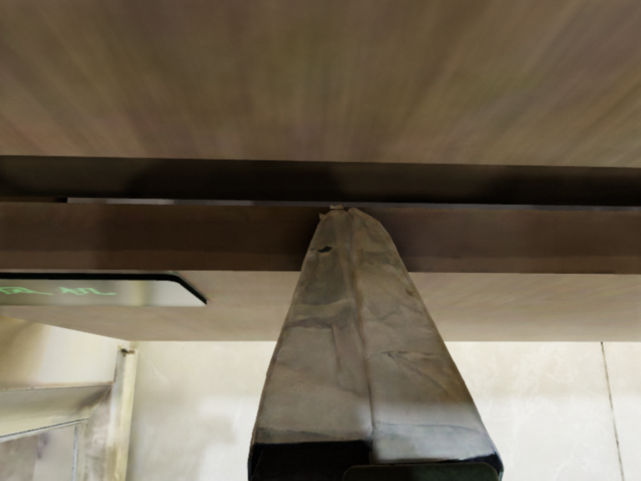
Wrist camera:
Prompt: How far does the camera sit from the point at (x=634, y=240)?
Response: 13.3 centimeters

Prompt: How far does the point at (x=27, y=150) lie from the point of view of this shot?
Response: 9.3 centimeters

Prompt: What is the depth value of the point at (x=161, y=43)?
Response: 6.3 centimeters

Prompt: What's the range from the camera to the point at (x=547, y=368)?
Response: 60.4 centimeters

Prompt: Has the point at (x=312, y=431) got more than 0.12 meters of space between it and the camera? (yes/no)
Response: no

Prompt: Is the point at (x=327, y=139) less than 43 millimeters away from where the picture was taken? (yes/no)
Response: no

